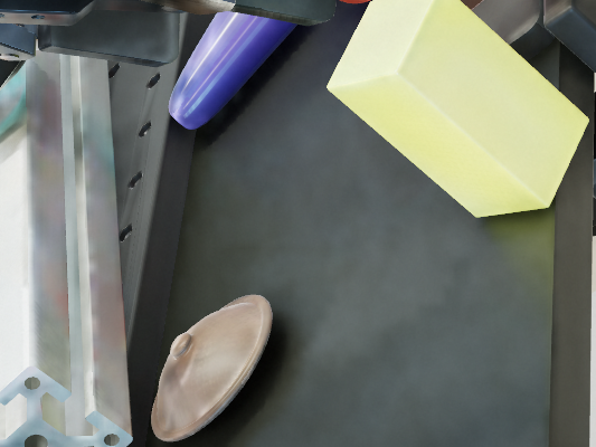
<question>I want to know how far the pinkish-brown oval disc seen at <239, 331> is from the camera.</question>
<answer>73.4 cm</answer>
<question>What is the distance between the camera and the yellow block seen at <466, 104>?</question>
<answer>66.2 cm</answer>
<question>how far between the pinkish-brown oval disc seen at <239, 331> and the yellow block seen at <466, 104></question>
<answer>11.1 cm</answer>
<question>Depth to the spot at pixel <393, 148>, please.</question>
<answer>76.0 cm</answer>
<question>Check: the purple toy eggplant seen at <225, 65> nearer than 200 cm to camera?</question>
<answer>Yes</answer>
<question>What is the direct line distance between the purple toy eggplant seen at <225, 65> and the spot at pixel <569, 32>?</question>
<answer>15.8 cm</answer>
